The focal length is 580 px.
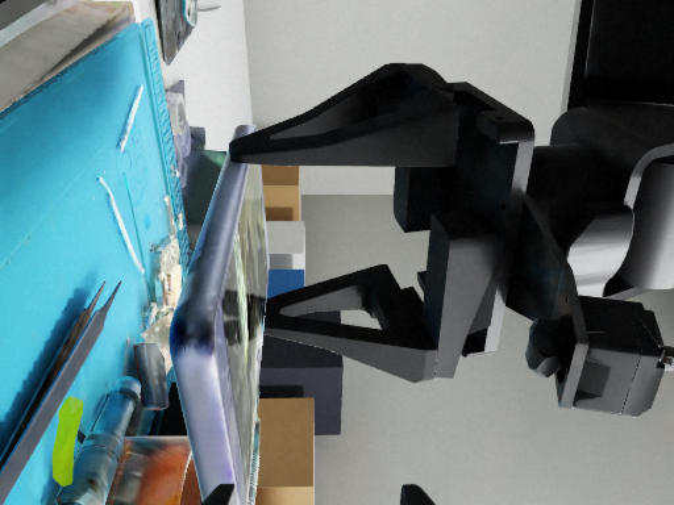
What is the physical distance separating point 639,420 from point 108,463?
0.86 meters

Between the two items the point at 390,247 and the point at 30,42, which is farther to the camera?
the point at 390,247

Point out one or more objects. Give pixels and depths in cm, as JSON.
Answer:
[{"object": "blue-grey cylinder", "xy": [123, 403], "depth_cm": 27.0}, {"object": "small dark block", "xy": [159, 396], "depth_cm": 31.0}, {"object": "phone", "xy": [221, 262], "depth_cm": 14.7}, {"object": "green tape scrap", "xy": [73, 404], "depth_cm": 22.8}, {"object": "dark metal tweezers", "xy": [11, 470], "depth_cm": 18.1}, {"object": "flat board", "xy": [46, 41], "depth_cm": 25.5}]

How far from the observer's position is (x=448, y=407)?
886 mm

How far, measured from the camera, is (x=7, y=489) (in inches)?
7.04

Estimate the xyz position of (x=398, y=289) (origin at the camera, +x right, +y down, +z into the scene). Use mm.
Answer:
(29, 17, 270)

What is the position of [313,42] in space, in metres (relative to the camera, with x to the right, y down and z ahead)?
(-0.045, -0.408, 1.127)

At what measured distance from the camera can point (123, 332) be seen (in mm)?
305

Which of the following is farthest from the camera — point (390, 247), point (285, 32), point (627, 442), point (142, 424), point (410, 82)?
point (390, 247)

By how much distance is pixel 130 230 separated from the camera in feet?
1.04

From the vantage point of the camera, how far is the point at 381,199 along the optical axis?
4.380 ft

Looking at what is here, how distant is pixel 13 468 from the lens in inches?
7.16

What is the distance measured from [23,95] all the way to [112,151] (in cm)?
8.1

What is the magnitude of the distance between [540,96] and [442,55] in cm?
23.2

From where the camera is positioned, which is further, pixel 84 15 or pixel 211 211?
pixel 84 15

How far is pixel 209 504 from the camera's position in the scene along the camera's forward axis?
9.2 cm

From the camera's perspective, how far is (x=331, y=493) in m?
0.77

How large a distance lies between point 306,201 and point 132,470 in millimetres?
1097
